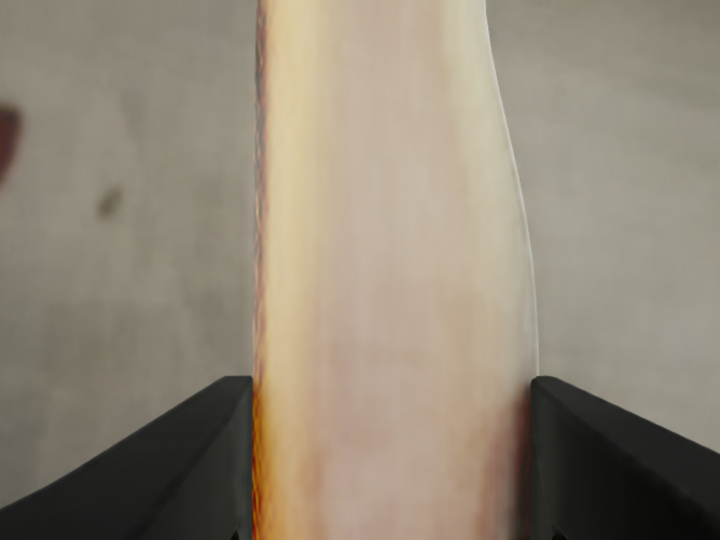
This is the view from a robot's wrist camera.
Do you think pixel <639, 350> or pixel <321, 507> is closer to the camera? Reply in plain English.
Answer:
Of pixel <639, 350> and pixel <321, 507>, the camera is closer to pixel <321, 507>.
Depth estimate for pixel <22, 286>, please. (in millimetres) Reply in plain English.
Answer:
The picture puts pixel <22, 286> at a depth of 193 mm.
what is distance between pixel <321, 507> and pixel <22, 286>
(in millimetres) Reply in plain English.
Answer:
The real-world distance between pixel <321, 507> and pixel <22, 286> is approximately 143 mm.
Which is nearer to us in this shot, pixel <489, 23> or pixel <421, 125>? Reply in plain English.
Answer:
Comparing pixel <489, 23> with pixel <421, 125>, the nearer to the camera is pixel <421, 125>.
From this vantage point, how far off is pixel <566, 246> in millimetres? Reply in plain English.
Answer:
The depth at pixel <566, 246> is 195 mm.
Checking: how far is pixel <489, 23> from pixel <566, 246> in millimetres? Reply in plain English.
Answer:
The vector from pixel <489, 23> to pixel <566, 246> has a length of 53 mm.
From the viewpoint of this shot, is pixel <630, 398> under 400 mm away? Write 1 for yes and 0 for no.
Answer:
1
How far do you reckon pixel <639, 350> is from pixel <630, 398> in millimetres? Reply in plain English.
Answer:
Pixel <639, 350> and pixel <630, 398> sit about 11 mm from each other.
